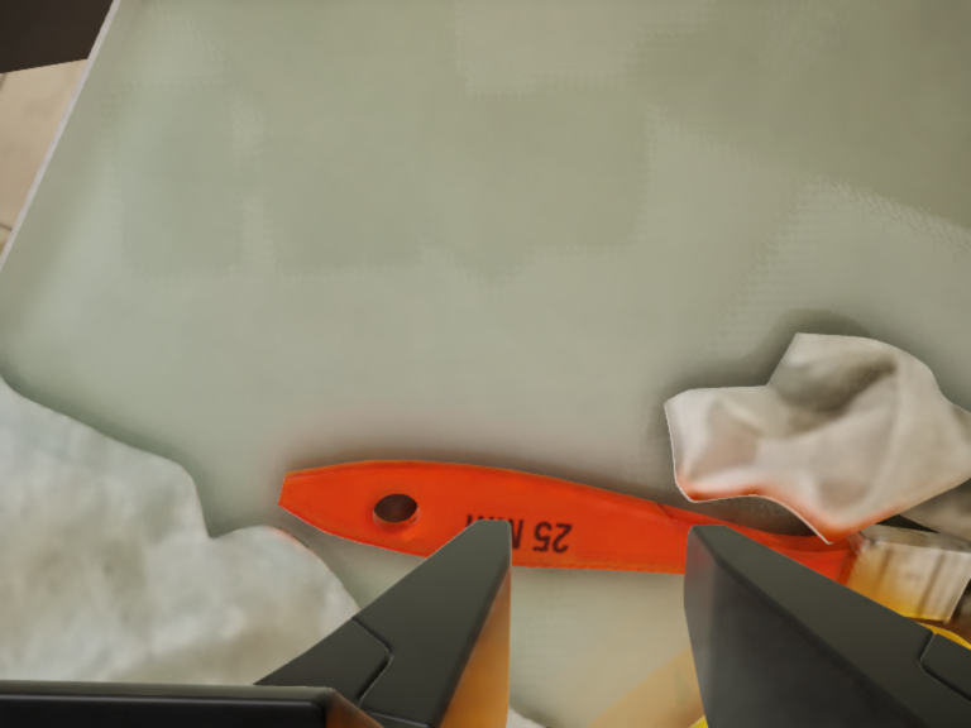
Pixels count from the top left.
(1) fingers to the small crumpled white wipe at (875, 444) how far
Measure in millimeters. Return JSON.
Solution: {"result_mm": 90}
(2) Would a 40 mm advance of the TCP along its approach vector fall short of the surface at (969, 320)? Return JSON.
Solution: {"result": true}
(3) How much should the hand move in the plane at right angles to the fingers to point right at the surface at (969, 320) in millimeters? Return JSON. Count left and down as positive.
Solution: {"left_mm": -87, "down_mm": -8}
(4) Is it a move to the right to line the TCP up with the surface at (96, 274)? Return JSON.
Solution: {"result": false}
(5) Identify whether the surface at (113, 264) is left or right of the gripper in the image. Return JSON.
Solution: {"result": "left"}
(6) Report the distance the surface at (113, 264) lies ahead of the fingertips along the gripper's heading. Measure in millimeters. Return JSON.
Solution: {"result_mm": 67}
